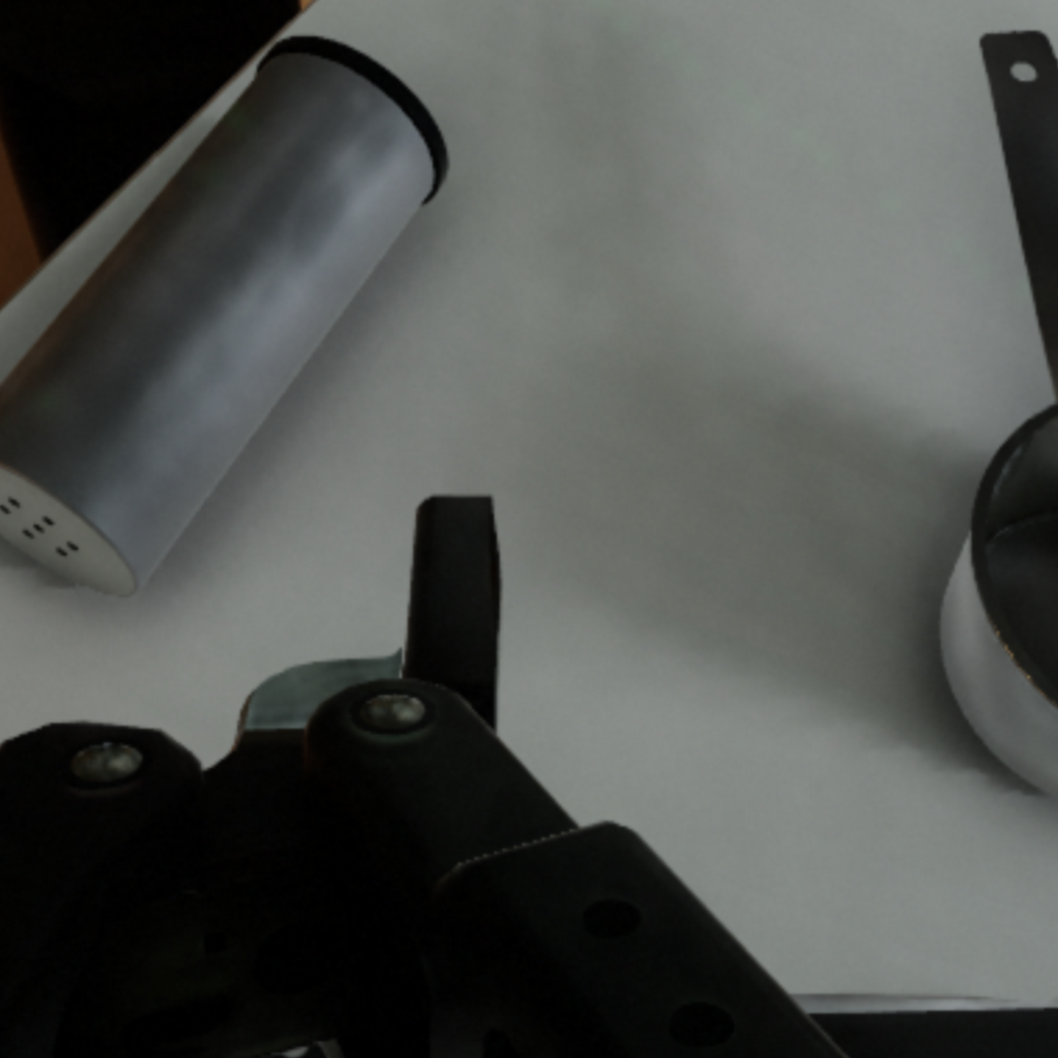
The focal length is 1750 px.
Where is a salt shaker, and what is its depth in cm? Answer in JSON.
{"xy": [185, 395], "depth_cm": 23.3}
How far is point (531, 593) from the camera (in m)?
0.254
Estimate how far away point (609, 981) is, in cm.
8.6
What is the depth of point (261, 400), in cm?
24.5
